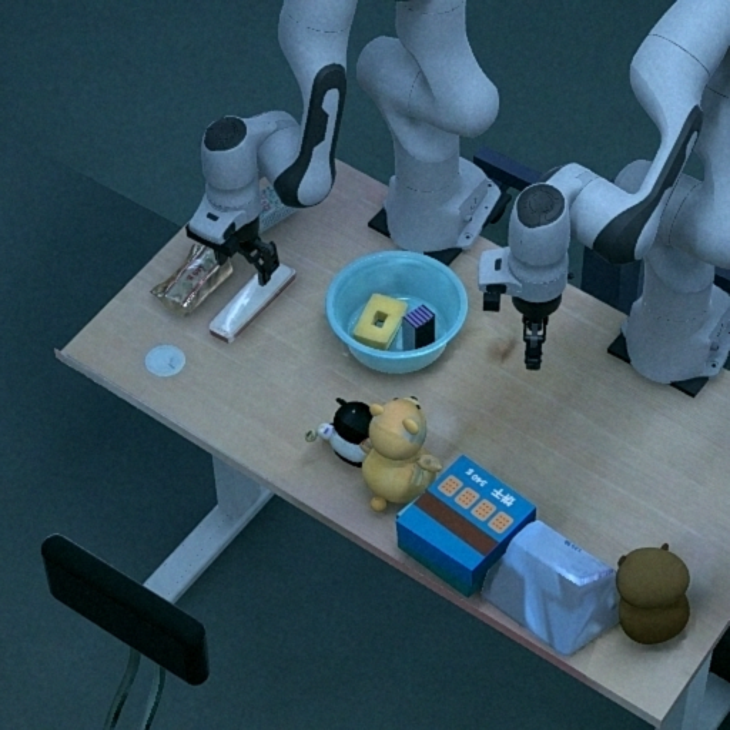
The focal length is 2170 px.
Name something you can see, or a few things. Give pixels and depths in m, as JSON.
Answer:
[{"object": "blue cookie box", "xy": [449, 513], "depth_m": 3.281}, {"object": "swivel chair", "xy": [111, 609], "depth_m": 3.185}, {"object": "yellow plush toy", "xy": [394, 441], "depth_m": 3.327}, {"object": "gold snack packet", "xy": [183, 297], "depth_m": 3.706}]

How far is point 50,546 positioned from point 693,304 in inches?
42.93

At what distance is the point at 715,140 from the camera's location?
10.835 feet

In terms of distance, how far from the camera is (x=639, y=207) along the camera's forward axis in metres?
3.08

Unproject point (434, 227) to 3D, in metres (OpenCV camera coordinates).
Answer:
(0.120, -0.239, 3.759)

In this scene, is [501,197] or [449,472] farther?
[501,197]

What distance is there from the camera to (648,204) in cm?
308.4

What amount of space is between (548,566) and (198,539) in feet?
3.94

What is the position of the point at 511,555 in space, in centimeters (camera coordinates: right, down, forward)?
(22.2, 28.9, 328.5)

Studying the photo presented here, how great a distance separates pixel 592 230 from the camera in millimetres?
3098

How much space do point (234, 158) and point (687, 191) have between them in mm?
713

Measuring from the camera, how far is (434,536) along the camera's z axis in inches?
128.16

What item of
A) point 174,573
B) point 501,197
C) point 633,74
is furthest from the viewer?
point 174,573

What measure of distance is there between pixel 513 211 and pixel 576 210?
0.10 metres

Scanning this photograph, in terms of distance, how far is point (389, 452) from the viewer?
10.952ft

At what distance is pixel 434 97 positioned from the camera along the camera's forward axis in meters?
3.51

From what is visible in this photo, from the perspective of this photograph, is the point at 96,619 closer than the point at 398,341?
Yes

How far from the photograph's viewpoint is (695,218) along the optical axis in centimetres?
332.5
